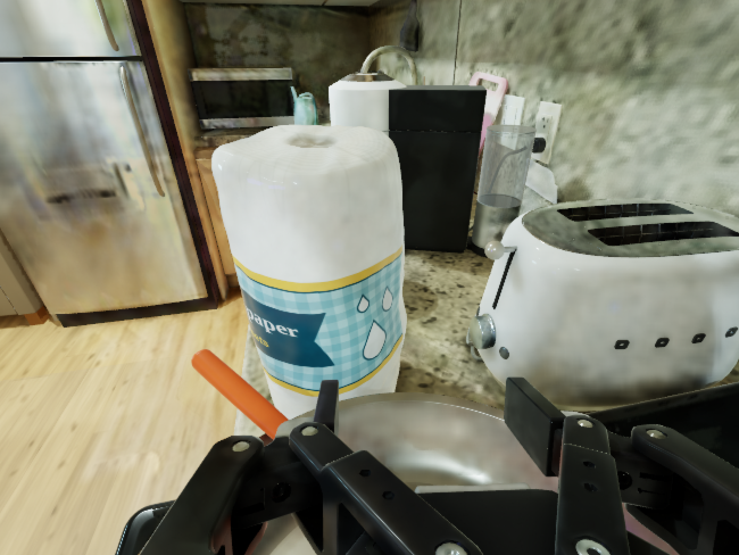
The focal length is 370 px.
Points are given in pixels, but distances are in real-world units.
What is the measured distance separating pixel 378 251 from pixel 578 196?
54.4 centimetres

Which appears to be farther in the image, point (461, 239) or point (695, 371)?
point (461, 239)

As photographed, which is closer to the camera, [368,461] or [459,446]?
[368,461]

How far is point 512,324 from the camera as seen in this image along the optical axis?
38.5cm

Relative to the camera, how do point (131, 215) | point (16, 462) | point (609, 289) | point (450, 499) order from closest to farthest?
point (450, 499), point (609, 289), point (16, 462), point (131, 215)

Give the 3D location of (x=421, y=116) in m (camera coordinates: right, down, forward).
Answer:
(0.089, -0.272, 0.627)

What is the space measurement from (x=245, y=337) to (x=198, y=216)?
2.161 feet

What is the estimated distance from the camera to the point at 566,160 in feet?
2.268

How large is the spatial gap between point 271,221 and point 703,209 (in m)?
0.472

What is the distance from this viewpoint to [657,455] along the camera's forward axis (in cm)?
10.3

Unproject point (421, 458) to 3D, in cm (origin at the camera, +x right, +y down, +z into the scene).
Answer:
(4.1, 14.1, 28.6)

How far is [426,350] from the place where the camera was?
1.649 ft

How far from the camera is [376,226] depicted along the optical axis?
291mm

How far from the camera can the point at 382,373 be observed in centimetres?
36.4

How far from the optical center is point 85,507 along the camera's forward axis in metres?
1.167

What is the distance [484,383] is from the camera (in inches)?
17.70

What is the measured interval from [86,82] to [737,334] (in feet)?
6.412
